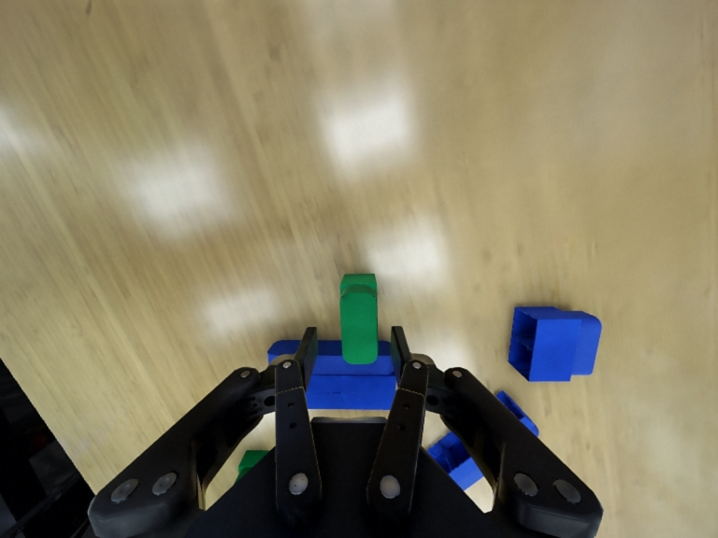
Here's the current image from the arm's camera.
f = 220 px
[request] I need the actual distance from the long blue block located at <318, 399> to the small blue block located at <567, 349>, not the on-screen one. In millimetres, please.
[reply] 234 millimetres
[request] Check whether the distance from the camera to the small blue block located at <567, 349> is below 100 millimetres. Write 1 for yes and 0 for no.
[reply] 0
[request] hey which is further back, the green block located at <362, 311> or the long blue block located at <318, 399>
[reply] The long blue block
